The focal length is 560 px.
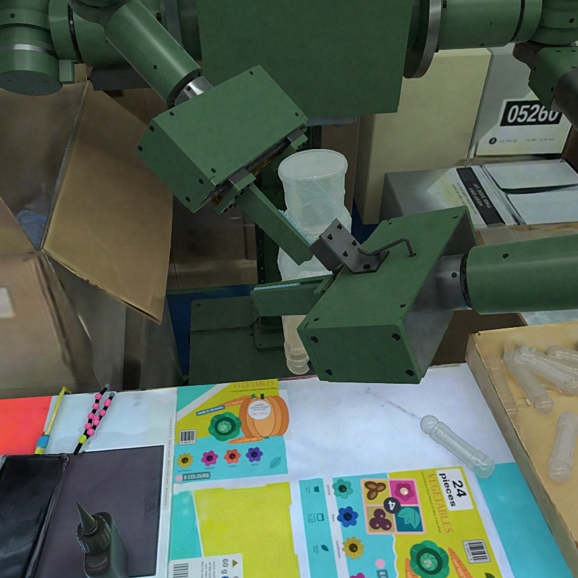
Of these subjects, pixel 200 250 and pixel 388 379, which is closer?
pixel 388 379

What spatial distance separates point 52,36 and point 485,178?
1688mm

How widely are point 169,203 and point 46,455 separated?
0.464 meters

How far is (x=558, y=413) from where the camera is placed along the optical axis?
709 mm

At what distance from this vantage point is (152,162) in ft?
1.469

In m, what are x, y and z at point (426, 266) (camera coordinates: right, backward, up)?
(0.087, -0.357, 0.015)

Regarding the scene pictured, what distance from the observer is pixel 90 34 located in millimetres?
708

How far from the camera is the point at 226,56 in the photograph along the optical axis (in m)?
0.714

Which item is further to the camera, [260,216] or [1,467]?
[1,467]

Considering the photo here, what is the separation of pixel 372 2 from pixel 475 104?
4.529ft

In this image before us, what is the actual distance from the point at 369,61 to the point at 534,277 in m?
0.516

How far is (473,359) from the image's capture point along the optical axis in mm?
736

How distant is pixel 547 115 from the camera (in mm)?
1981

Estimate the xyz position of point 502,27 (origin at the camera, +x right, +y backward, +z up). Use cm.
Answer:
(29.3, -76.1, 35.8)

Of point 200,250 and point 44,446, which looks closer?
point 44,446

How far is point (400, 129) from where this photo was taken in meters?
1.963

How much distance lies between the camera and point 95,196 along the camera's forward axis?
80.8 cm

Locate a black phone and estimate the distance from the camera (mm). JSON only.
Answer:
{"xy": [6, 537], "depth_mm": 587}
